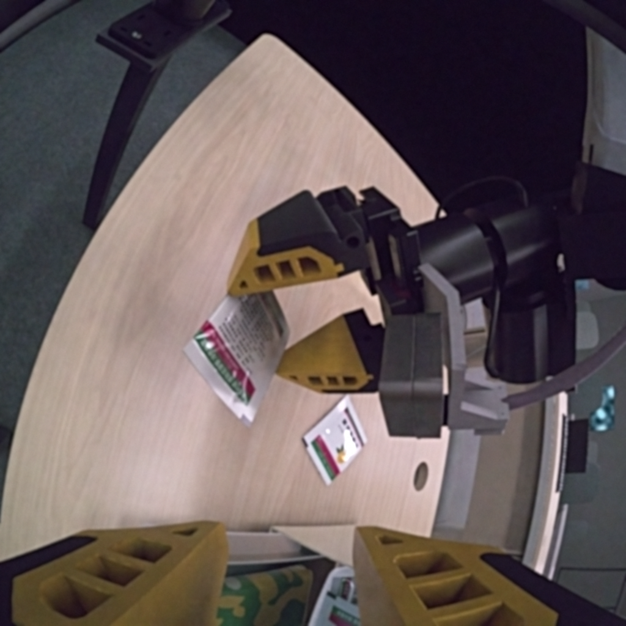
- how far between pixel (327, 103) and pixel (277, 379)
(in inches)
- 16.7 in
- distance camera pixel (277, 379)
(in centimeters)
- 30.4 cm
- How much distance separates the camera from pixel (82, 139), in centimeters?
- 72.2 cm
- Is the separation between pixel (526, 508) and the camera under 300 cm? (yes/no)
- yes
